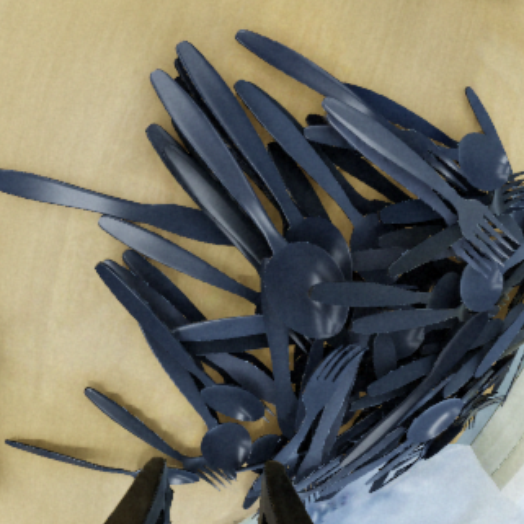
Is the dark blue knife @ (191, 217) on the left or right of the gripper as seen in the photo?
left
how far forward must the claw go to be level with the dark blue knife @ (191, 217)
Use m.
0.122 m
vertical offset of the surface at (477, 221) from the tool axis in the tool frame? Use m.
up by 0.045 m
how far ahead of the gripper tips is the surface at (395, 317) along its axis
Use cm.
10.6 cm
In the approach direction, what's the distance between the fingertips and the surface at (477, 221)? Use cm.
12.2 cm
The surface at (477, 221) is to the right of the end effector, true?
yep
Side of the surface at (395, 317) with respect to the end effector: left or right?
right
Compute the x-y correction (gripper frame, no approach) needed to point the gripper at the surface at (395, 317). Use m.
right by 0.098 m, down by 0.011 m
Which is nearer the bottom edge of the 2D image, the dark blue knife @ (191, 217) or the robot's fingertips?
the robot's fingertips
